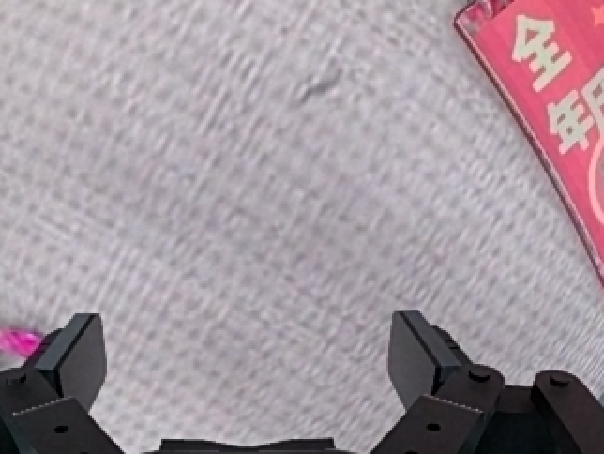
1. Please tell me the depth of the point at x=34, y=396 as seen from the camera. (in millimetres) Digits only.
88
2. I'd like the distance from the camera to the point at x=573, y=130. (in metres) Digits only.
0.204
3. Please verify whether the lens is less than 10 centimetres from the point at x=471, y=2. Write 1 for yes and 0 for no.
0
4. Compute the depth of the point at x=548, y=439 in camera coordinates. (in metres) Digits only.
0.098
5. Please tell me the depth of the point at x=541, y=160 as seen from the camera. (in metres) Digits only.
0.212
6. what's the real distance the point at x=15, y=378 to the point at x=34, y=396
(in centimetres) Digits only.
0.8
